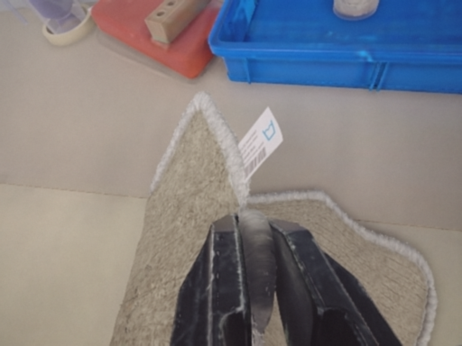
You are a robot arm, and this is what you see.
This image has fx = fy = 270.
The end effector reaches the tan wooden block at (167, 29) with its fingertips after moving 77 millimetres left, 92 millimetres up and 316 millimetres forward.
